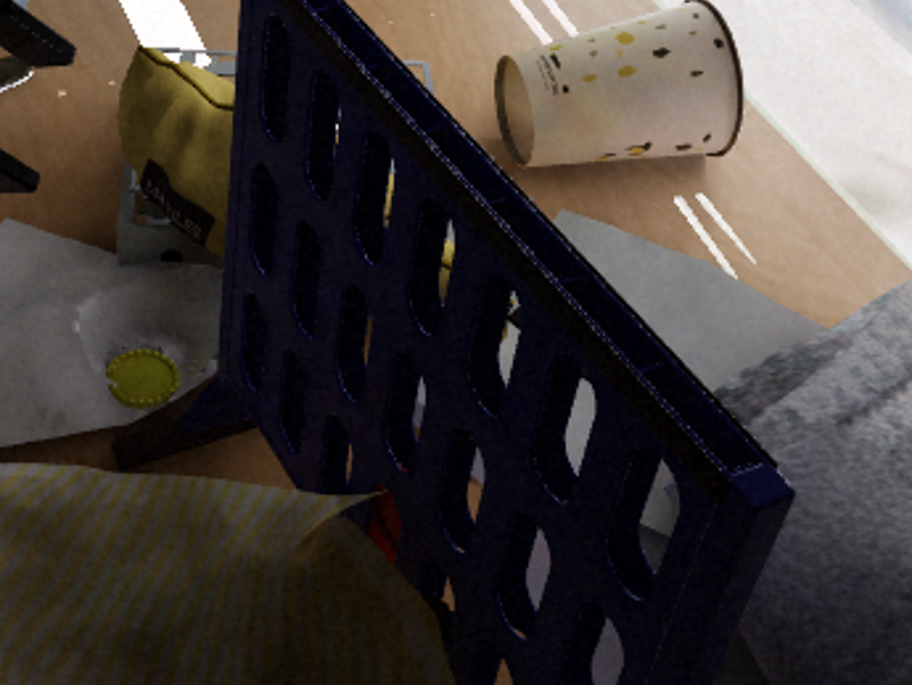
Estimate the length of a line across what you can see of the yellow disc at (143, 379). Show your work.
True span ≈ 3.0 cm
Opposite edges: (111, 379), (179, 379)
Span in pixels = 179 − 111 = 68 px
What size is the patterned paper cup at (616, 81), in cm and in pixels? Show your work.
True span ≈ 12.9 cm
Opposite edges: (494, 89), (742, 74)
Span in pixels = √((742 − 494)² + (89 − 74)²) = 248 px
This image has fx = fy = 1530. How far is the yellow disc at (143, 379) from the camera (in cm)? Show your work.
Distance = focal length × true span ÷ span in pixels = 1530 × 3.0 ÷ 68 = 67.5 cm
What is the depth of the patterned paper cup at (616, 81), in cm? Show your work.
Distance = focal length × true span ÷ span in pixels = 1530 × 12.9 ÷ 248 = 79.6 cm
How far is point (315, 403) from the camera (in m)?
0.551
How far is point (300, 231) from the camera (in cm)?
54.1
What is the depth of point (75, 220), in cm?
75.2
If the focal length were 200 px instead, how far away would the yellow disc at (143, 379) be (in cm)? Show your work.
Distance = focal length × true span ÷ span in pixels = 200 × 3.0 ÷ 68 = 8.8 cm
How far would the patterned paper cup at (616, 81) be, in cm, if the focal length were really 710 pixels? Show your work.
Distance = focal length × true span ÷ span in pixels = 710 × 12.9 ÷ 248 = 36.9 cm
